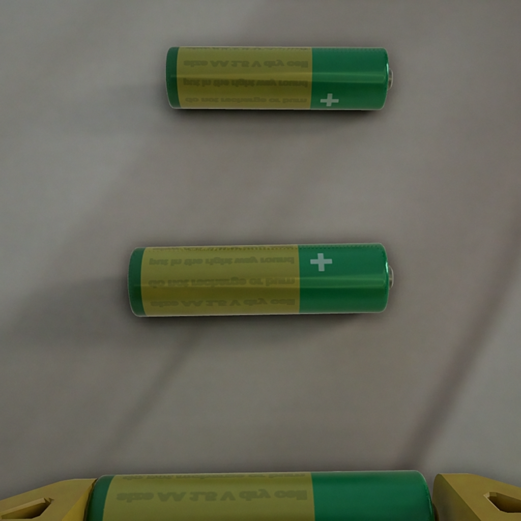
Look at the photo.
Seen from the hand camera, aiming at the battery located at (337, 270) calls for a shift up.
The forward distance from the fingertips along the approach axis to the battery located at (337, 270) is 3.1 cm.
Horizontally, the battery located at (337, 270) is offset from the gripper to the right.
